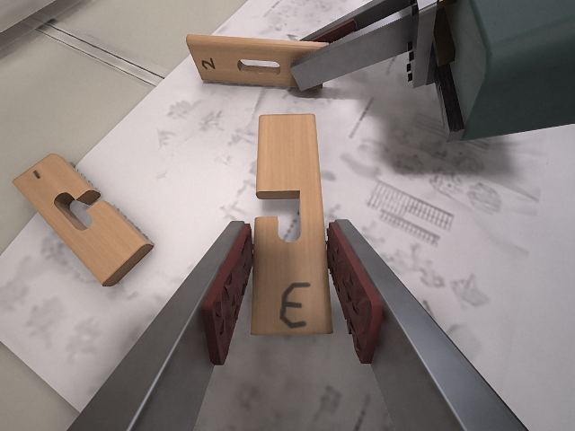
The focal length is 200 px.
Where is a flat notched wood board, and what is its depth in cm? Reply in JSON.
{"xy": [287, 283], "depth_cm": 6.9}
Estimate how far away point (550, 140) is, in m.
0.134
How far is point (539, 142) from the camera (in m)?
0.134
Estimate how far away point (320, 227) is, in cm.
7.5
